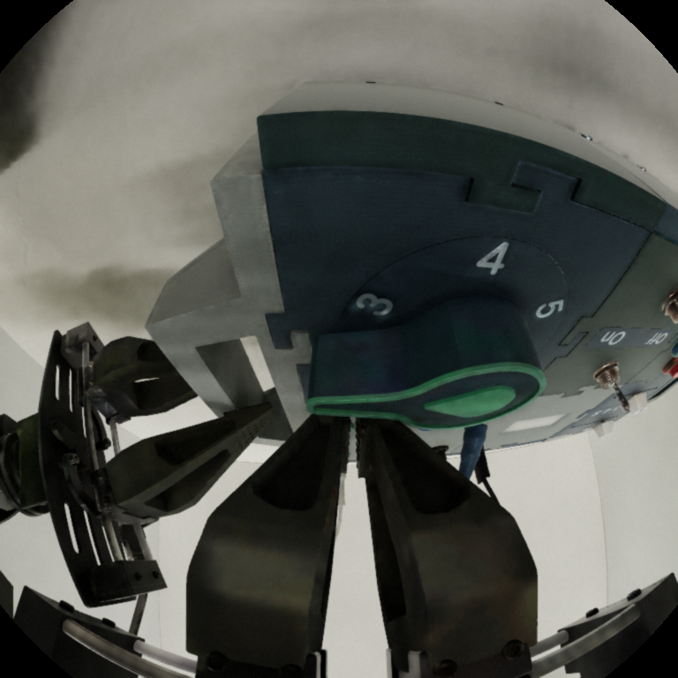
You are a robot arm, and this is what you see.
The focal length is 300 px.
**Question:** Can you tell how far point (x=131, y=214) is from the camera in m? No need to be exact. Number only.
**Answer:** 0.13

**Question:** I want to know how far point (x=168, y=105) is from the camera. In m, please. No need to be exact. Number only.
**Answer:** 0.08

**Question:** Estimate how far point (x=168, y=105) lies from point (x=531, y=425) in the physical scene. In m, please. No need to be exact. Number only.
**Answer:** 0.28

